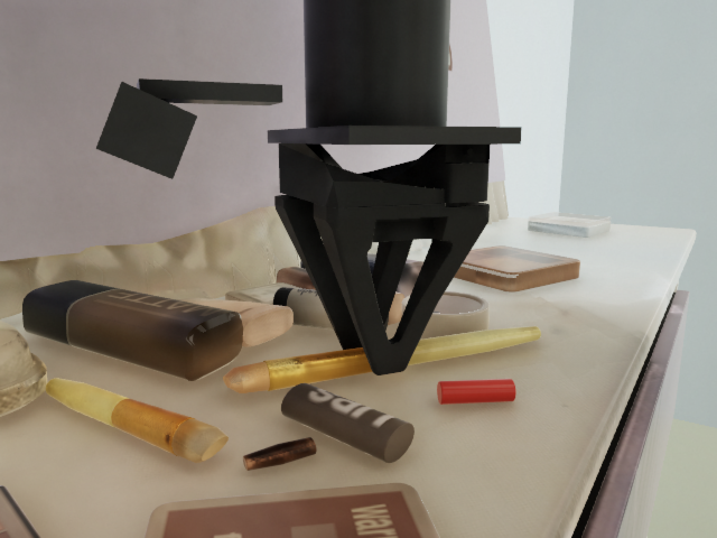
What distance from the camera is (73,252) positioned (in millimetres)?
350

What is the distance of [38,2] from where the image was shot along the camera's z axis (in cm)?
32.8

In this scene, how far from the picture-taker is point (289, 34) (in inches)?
16.26

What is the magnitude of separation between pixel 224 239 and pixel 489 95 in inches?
19.14

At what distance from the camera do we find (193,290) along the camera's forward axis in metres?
0.36

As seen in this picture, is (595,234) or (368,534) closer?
(368,534)

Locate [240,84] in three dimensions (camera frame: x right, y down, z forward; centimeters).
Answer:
(-4.1, -6.4, 19.6)

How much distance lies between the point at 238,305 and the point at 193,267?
0.08 metres

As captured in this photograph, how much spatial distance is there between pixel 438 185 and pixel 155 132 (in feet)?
0.33

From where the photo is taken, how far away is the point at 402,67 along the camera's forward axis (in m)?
0.20

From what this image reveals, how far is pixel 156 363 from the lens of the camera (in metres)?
0.25

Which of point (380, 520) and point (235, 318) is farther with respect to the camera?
point (235, 318)

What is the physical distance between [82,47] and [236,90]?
0.660ft

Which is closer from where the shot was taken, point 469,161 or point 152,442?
point 152,442

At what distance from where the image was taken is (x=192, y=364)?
0.24 m

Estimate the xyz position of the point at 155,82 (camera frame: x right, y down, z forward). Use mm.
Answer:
(-67, -61, 186)

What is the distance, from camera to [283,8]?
1.338ft
